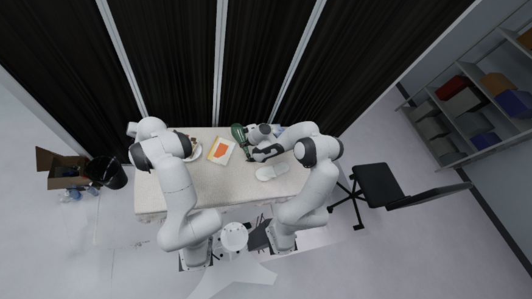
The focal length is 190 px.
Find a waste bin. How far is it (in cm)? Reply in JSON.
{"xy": [110, 166], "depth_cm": 173.7}
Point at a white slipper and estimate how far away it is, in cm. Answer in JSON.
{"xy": [261, 172], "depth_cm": 136.7}
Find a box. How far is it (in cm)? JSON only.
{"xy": [79, 171], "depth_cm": 150.6}
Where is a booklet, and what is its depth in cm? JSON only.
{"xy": [224, 161], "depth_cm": 133.5}
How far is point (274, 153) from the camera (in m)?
0.971
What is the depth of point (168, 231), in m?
0.702
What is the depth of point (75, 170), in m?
1.498
